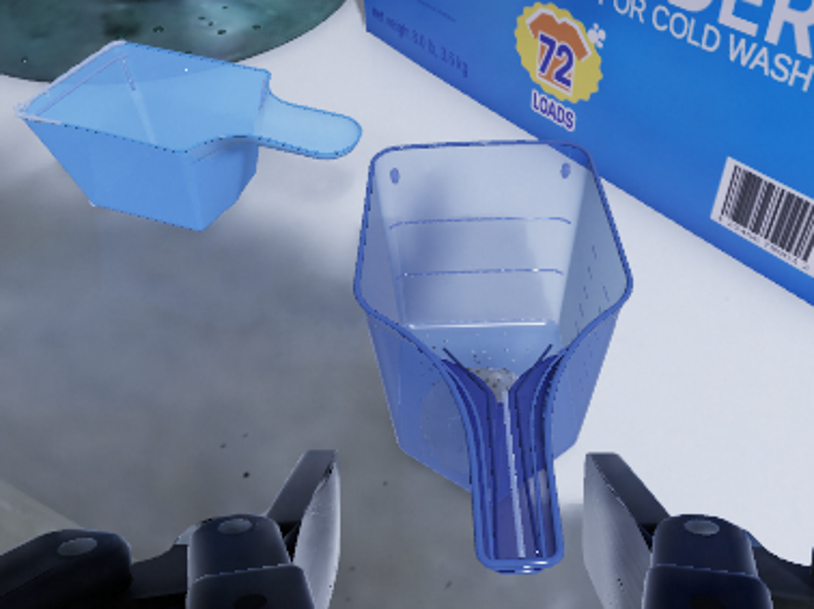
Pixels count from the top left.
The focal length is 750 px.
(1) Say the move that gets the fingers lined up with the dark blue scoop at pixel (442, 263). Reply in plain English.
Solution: In the plane at right angles to the fingers, the tool must move to align with the dark blue scoop at pixel (442, 263) by 0.3 centimetres left and 3.9 centimetres up.
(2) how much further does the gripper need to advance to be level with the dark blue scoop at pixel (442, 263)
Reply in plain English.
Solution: Along where the gripper points, the separation between its tips and the dark blue scoop at pixel (442, 263) is 9.9 centimetres.
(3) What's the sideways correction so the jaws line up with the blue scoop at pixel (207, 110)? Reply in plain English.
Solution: Centering the tool tip on the blue scoop at pixel (207, 110) calls for a sideways translation of 10.0 centimetres left.
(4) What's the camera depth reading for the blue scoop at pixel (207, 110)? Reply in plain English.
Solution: From where the picture was taken, the blue scoop at pixel (207, 110) is about 31.1 centimetres away.
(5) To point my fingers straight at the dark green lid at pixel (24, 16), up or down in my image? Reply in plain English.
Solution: In this camera frame, the fingers aim at the dark green lid once they move up.
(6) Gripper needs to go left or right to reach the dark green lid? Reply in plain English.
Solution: From the hand's current position, the dark green lid is to the left.
